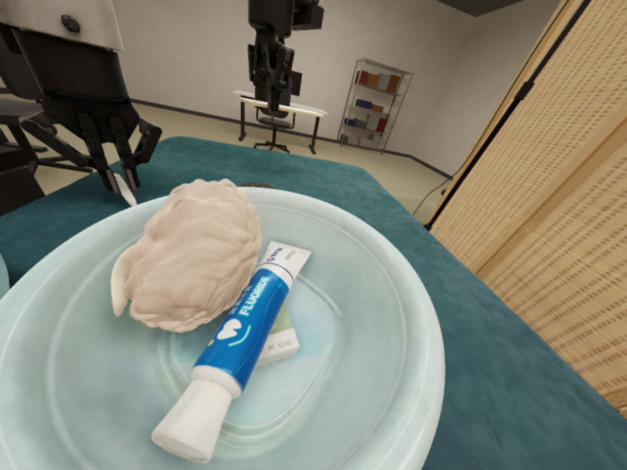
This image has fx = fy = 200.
**Question:** Which lies at the greater depth: the bath puff at column 184, row 249 or pixel column 42, row 85?
**Answer:** pixel column 42, row 85

**Question:** From where this photo was taken, how far away is pixel column 261, row 312, in m?
**Answer:** 0.151 m

**Question:** what depth is the toothpaste tube at column 281, row 263 at
Give it in m.
**Answer:** 0.202 m

**Question:** Which of these is closer to the viewer: pixel column 41, row 55 or pixel column 61, row 104?
**Answer:** pixel column 41, row 55

**Question:** Which one's further back, pixel column 360, row 325 or pixel column 425, row 338?
**Answer:** pixel column 360, row 325

